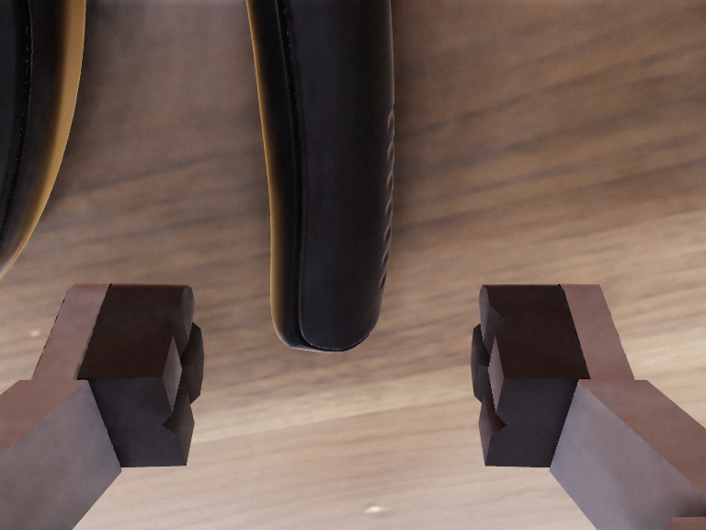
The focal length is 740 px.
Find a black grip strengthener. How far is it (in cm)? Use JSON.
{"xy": [315, 119], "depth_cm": 9.9}
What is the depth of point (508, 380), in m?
0.082
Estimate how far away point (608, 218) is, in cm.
14.1
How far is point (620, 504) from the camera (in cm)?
8.2
